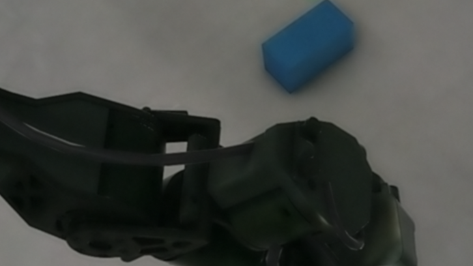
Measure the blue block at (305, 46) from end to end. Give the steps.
Actual span ≈ 9.1 cm
Edge pixels: (269, 73), (347, 17)
Apparent span = √((347 − 269)² + (73 − 17)²) = 96 px
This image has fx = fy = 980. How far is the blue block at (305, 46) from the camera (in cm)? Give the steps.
Distance from the camera = focal length × actual span ÷ apparent span = 980 × 9.1 ÷ 96 = 92.9 cm
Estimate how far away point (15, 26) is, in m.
1.009
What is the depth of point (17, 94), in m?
0.494
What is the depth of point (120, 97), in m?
0.960
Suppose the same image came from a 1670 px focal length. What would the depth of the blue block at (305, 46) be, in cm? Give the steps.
Distance from the camera = focal length × actual span ÷ apparent span = 1670 × 9.1 ÷ 96 = 158.3 cm
